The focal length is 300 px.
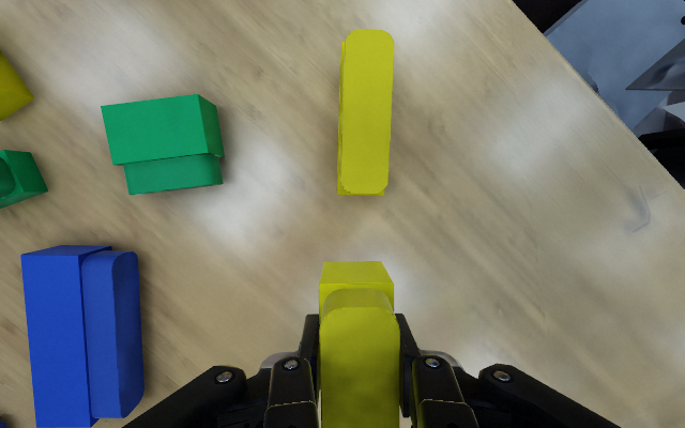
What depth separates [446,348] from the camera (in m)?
0.251

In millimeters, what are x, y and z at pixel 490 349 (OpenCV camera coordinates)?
(124, 113, 252)

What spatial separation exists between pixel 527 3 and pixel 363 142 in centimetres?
113.7

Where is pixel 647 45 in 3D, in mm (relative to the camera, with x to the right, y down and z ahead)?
(825, -457, 814)

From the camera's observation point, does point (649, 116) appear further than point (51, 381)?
Yes

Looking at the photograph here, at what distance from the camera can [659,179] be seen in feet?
0.788

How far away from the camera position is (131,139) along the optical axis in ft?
0.642

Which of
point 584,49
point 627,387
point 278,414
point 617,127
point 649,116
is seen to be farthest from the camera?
point 649,116

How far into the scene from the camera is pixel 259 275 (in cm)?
24.0

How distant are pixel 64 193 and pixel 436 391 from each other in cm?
28.7

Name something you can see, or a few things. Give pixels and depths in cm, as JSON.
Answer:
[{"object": "yellow block", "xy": [368, 367], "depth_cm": 10.5}, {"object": "green block", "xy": [165, 152], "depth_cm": 19.7}, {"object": "large blue block", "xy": [90, 291], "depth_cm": 20.7}]

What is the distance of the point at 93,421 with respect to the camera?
21.9 cm

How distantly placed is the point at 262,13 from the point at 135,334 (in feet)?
0.855

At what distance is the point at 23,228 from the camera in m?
0.231

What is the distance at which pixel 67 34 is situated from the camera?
0.217 meters

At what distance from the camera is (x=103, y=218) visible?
232 millimetres

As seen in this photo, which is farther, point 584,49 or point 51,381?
point 584,49

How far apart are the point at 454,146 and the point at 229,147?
0.173 m
